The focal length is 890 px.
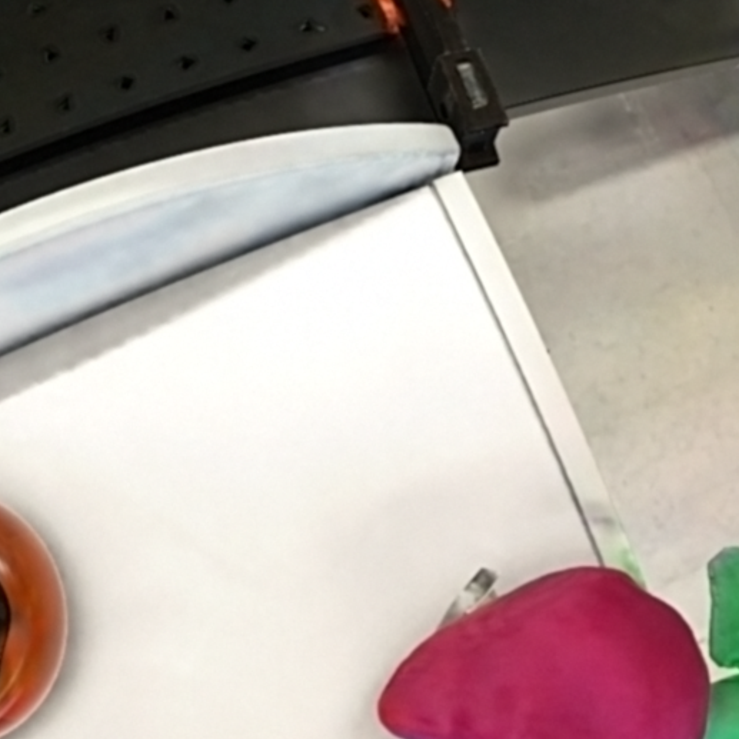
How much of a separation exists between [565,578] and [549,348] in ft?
3.01

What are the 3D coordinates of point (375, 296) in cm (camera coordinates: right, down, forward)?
(0.1, -1.8, 22.2)

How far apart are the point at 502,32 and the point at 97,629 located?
29.4 centimetres

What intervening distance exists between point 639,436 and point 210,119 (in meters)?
0.86

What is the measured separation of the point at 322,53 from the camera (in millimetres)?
340

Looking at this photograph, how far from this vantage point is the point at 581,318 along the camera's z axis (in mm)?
1099

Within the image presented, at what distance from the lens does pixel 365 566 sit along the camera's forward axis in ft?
0.69

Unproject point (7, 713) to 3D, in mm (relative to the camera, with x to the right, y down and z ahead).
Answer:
(-79, 75, 173)

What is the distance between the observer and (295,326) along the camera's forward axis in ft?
0.72

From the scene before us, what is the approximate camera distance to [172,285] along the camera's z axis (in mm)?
217

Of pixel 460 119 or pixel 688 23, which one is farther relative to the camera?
pixel 688 23

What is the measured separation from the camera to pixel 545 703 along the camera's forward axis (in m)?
0.16

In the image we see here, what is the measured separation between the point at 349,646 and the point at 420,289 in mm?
90

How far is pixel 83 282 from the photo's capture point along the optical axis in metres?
0.20

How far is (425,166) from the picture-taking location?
223mm

